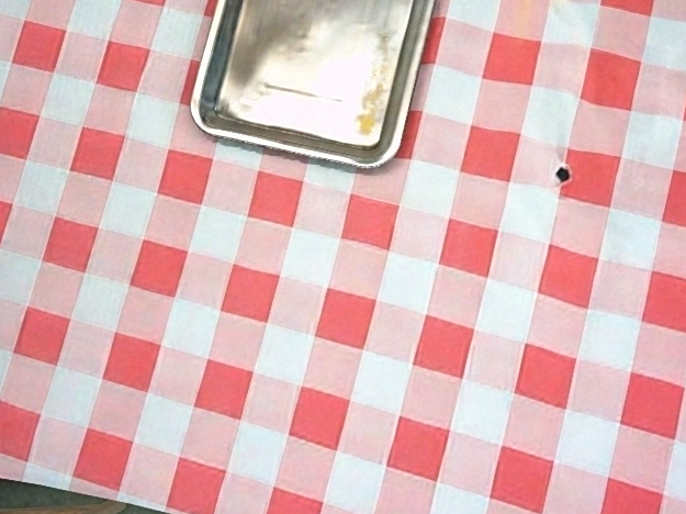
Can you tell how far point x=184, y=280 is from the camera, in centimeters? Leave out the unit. 72.4
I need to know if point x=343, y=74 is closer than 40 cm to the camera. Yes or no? no
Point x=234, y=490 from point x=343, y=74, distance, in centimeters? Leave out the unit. 34.5
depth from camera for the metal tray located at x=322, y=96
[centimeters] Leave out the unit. 73.1
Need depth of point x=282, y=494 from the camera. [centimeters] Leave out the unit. 69.4
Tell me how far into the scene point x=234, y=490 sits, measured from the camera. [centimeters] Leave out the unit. 69.8
